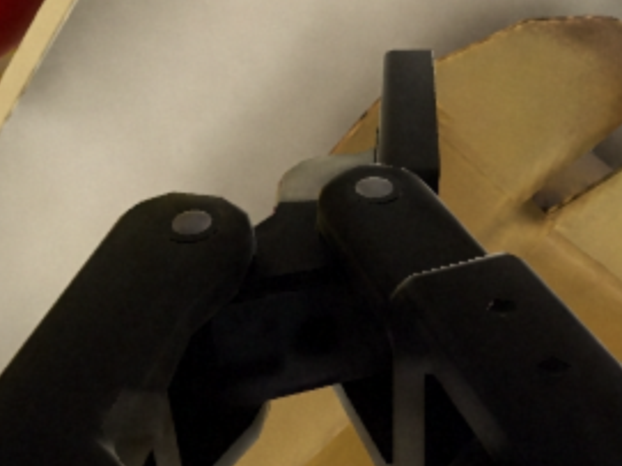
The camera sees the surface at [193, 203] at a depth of 0.121 metres.
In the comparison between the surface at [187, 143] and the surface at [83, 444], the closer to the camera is the surface at [83, 444].
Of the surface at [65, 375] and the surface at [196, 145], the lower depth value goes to the surface at [65, 375].
